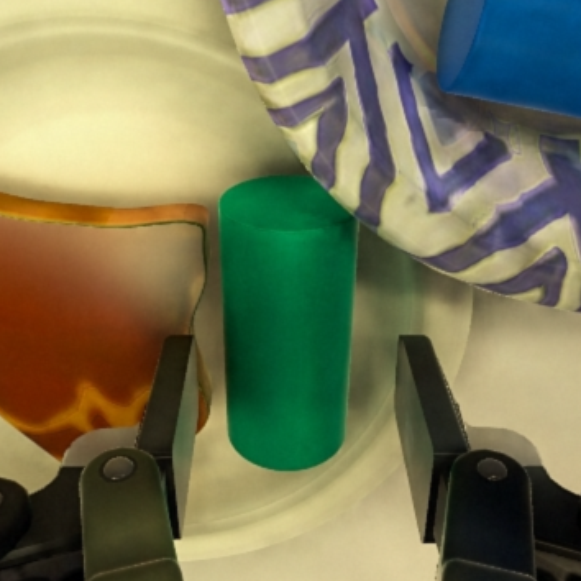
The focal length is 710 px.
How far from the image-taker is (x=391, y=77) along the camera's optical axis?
127mm

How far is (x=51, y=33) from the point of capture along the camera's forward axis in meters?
0.126

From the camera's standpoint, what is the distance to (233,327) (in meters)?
0.145

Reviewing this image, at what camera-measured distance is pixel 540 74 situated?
0.115 metres

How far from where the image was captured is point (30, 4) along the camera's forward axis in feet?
0.397

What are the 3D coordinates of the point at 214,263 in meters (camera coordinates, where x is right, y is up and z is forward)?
(-0.018, 0.006, 0.164)

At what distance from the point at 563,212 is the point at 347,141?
0.156ft

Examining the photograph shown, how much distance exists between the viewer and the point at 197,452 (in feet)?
0.631

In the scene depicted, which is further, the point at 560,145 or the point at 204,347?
the point at 204,347

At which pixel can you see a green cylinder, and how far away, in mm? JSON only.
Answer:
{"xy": [278, 219], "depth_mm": 132}

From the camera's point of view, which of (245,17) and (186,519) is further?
(186,519)

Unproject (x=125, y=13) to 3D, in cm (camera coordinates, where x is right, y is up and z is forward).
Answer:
(-2.9, 4.9, 12.3)

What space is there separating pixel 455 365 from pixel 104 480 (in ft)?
0.282

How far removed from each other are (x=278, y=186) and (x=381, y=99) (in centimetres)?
3.3

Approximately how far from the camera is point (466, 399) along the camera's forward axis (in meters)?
0.189

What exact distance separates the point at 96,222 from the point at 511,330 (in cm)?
10.4

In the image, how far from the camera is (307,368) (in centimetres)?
14.5

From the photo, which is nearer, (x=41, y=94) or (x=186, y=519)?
(x=41, y=94)
